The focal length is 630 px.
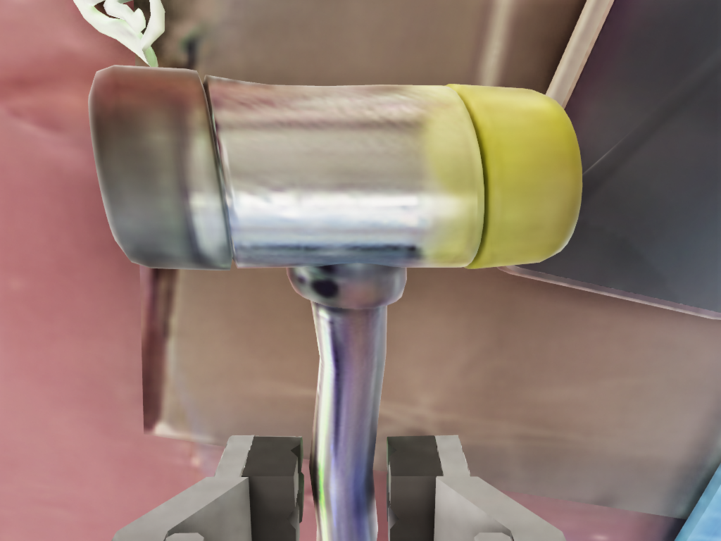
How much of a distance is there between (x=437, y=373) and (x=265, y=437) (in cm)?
6.9

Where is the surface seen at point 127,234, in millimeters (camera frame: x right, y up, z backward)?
(-33, 5, -89)

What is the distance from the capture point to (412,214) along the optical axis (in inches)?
3.45

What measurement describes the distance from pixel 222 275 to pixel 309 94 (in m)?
0.086

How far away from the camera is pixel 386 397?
18.5 centimetres

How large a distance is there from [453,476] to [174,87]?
79 mm

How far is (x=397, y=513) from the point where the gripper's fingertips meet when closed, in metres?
0.021

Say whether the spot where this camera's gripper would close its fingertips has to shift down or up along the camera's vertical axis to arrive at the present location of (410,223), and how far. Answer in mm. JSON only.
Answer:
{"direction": "up", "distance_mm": 47}

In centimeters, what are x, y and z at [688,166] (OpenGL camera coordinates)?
(7.3, 2.3, -14.1)

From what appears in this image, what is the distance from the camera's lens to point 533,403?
7.34 inches

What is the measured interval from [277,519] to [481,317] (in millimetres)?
83

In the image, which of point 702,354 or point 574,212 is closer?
point 574,212

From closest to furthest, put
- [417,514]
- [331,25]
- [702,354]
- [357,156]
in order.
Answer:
[357,156] < [417,514] < [331,25] < [702,354]

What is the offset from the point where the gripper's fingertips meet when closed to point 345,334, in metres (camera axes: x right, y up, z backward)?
(0.001, 0.030, 0.027)

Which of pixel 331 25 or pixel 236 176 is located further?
pixel 331 25

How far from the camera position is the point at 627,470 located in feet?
0.650

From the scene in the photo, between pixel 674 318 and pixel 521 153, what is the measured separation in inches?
4.50

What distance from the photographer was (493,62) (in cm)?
14.5

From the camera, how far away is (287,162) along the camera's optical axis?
8.7 cm

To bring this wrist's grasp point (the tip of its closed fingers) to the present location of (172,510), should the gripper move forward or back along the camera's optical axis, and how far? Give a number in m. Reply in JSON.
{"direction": "back", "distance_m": 0.032}

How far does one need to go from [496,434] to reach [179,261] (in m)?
0.129

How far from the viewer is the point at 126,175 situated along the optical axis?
85 mm

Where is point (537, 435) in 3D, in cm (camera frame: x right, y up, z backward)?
(5.4, -5.0, -19.2)

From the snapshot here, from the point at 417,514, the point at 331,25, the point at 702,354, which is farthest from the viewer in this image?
the point at 702,354

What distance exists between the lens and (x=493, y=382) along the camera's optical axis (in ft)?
0.601

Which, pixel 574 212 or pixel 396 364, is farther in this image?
pixel 396 364

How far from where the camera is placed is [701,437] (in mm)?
193
